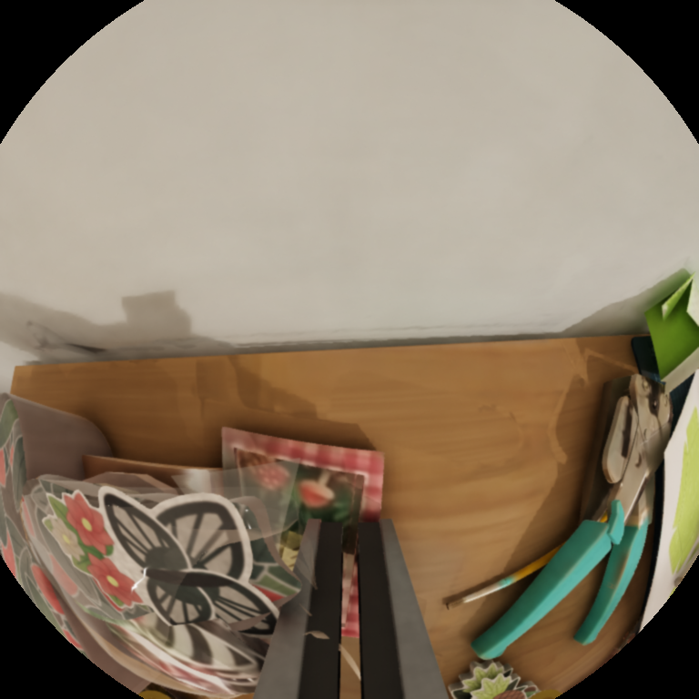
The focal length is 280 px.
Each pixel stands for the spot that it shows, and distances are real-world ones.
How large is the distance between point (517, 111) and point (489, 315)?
101 millimetres

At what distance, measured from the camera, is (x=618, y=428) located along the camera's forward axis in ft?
0.30

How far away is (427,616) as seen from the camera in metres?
0.09

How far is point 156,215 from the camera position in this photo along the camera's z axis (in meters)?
0.06

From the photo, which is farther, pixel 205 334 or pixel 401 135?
pixel 205 334

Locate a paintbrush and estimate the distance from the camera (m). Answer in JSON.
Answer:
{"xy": [477, 594], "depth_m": 0.086}

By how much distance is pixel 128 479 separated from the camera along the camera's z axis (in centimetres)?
7.0

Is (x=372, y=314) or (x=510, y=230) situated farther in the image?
(x=372, y=314)

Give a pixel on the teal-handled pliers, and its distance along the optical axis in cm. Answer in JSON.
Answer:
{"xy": [638, 404], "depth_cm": 9.3}

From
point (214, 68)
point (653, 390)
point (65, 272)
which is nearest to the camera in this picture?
point (214, 68)

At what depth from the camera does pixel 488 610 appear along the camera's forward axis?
8.4cm

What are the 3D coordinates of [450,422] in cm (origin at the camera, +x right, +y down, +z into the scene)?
(4.7, 3.4, 12.2)

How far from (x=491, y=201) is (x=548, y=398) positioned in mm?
116

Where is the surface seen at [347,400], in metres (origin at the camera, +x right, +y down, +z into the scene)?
(-0.001, 0.023, 0.126)

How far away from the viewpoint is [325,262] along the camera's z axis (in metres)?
0.09

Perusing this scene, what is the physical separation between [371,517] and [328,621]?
4.8cm

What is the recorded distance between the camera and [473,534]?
0.10 meters

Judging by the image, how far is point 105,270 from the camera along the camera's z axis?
7.0 cm

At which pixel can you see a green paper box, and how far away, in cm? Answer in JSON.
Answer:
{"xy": [663, 331], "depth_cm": 9.5}

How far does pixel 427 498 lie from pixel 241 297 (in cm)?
11.5
